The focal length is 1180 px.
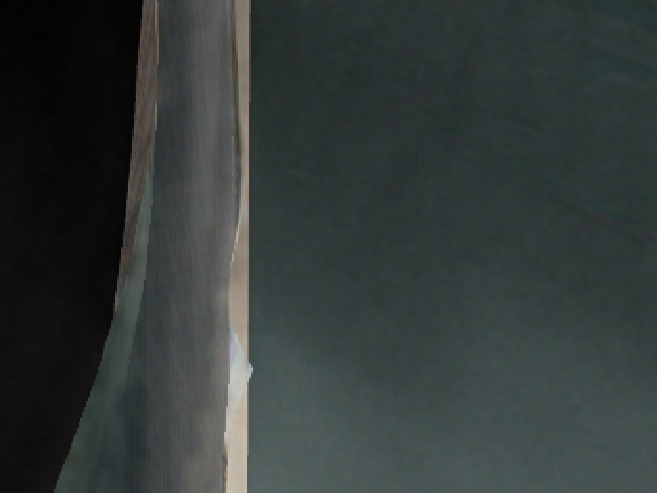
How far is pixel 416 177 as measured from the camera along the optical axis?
6.95 inches

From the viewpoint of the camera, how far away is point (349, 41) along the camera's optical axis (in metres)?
0.170

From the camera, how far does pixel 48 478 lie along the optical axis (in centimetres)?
18.8

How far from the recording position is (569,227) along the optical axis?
16.3cm

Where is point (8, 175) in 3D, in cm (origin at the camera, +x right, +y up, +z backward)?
(-4.0, 0.9, -14.9)

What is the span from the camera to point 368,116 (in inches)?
6.93

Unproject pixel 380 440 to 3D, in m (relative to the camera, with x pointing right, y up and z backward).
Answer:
(0.010, -0.036, -0.219)

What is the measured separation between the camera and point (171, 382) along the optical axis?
0.104 metres

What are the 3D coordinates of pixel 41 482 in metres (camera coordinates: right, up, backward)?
(-0.045, -0.037, -0.187)

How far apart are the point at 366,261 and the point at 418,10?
0.049m

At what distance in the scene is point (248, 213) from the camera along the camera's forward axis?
207mm

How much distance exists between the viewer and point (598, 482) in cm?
18.7

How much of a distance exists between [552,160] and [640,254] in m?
0.017

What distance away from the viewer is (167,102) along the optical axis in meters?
0.092
